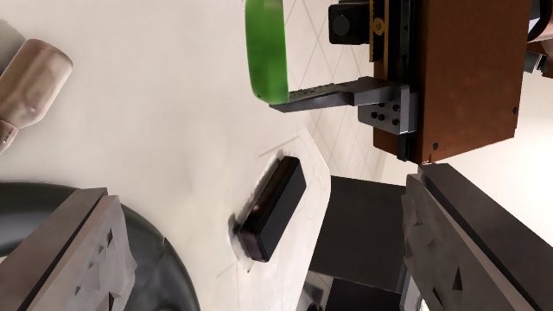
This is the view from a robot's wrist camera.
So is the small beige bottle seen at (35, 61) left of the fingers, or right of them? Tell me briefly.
Left.

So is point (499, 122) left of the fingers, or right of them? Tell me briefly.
Right.

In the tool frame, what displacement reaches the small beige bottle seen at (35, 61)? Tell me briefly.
It's 14.0 cm left, 1.3 cm down and 23.9 cm forward.

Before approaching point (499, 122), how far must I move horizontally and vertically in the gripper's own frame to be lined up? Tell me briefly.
Go 14.9 cm right and 4.9 cm down.

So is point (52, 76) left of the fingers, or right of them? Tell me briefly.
Left.

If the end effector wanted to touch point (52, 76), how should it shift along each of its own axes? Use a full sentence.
It's 13.3 cm left, 2.3 cm down and 24.1 cm forward in the gripper's frame.

